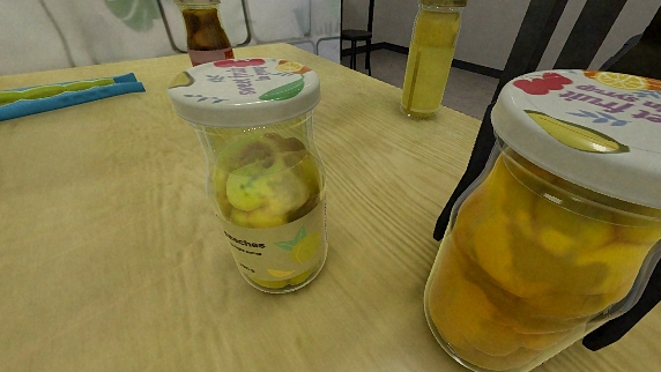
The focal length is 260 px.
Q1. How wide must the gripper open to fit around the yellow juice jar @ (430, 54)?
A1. The yellow juice jar @ (430, 54) has a width of 54 millimetres.

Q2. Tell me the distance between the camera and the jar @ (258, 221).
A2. Looking through the camera, the jar @ (258, 221) is about 118 millimetres away.

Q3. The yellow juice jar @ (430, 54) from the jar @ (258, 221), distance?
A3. Measured in 3D, the distance from the yellow juice jar @ (430, 54) to the jar @ (258, 221) is 301 millimetres.

